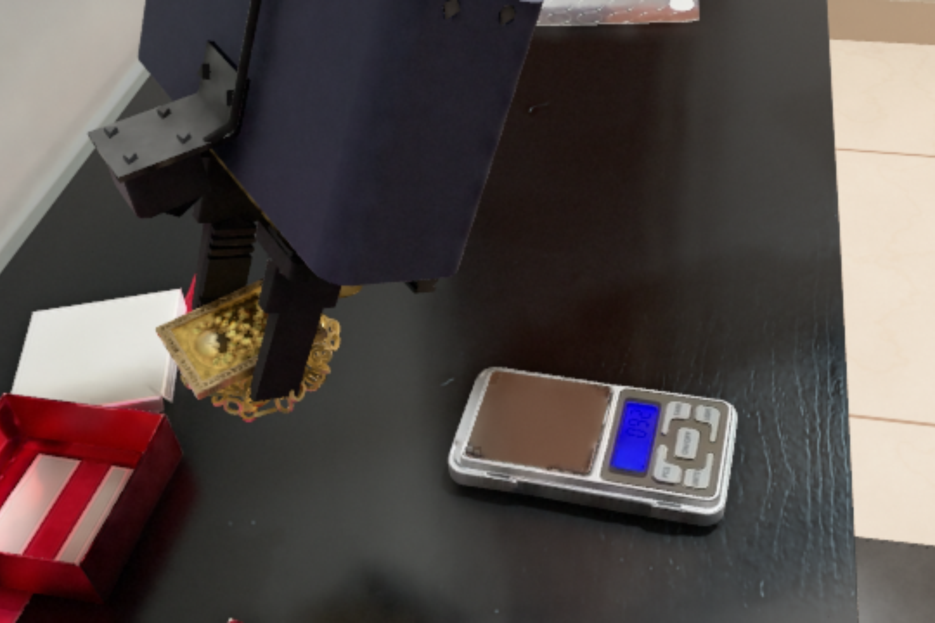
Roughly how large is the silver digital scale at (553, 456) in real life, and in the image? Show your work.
Actual size ~ 11.8 cm
Edges: (460, 421), (730, 466)
Apparent size = sqrt((730 - 460)**2 + (466 - 421)**2) = 274 px
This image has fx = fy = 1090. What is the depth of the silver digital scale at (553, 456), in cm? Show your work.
Depth = focal length * actual size / apparent size = 1090 * 11.8 / 274 = 46.9 cm
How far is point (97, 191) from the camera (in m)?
0.63
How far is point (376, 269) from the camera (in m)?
0.29
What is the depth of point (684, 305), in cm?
54.4
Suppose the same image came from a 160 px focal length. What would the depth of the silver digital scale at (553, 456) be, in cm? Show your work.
Depth = focal length * actual size / apparent size = 160 * 11.8 / 274 = 6.9 cm
